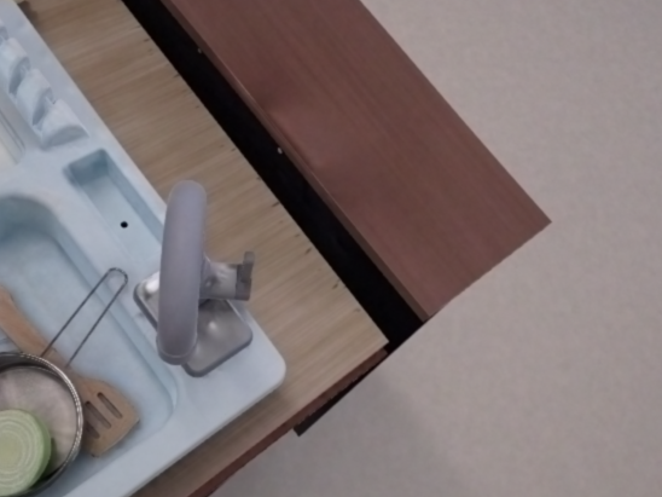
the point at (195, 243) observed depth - 31.0 centimeters.
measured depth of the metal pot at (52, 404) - 48.0 centimeters.
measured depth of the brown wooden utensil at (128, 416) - 49.4 centimeters.
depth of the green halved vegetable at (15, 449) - 43.8 centimeters.
